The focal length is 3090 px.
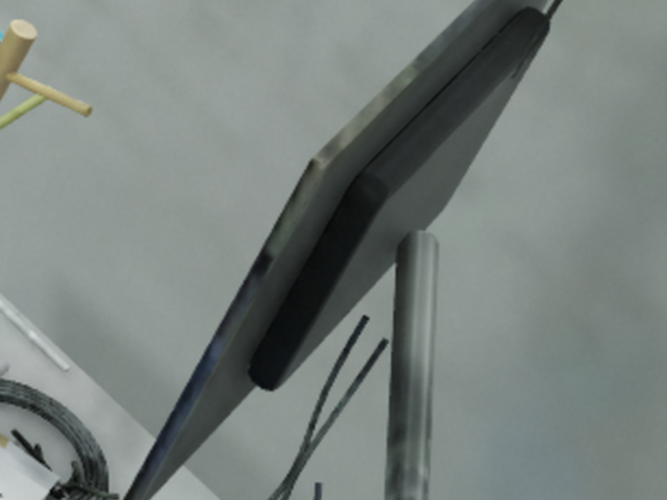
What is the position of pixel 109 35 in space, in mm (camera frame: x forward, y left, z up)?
(3289, 239, 229)

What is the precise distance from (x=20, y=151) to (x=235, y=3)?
1.149 ft

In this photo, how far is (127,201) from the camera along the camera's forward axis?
334.3 centimetres

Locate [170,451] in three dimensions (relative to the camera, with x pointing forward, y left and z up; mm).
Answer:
(2312, 122, -150)

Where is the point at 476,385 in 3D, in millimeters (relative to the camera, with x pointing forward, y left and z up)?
(3183, -147, -139)

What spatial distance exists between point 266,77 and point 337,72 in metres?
0.088

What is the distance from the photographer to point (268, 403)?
332.6 cm

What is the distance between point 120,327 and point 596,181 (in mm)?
629

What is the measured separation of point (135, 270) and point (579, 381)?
0.535m

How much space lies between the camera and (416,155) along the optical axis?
2.348 m

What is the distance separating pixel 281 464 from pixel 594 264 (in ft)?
1.541

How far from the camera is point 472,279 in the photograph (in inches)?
123.88

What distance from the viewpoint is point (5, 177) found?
3420mm

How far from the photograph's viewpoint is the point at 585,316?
309.2 cm

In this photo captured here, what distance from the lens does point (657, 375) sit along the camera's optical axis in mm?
3070

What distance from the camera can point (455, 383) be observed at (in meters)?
3.195

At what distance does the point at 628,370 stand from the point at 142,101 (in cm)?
60.7

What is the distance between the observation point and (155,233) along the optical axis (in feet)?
10.945
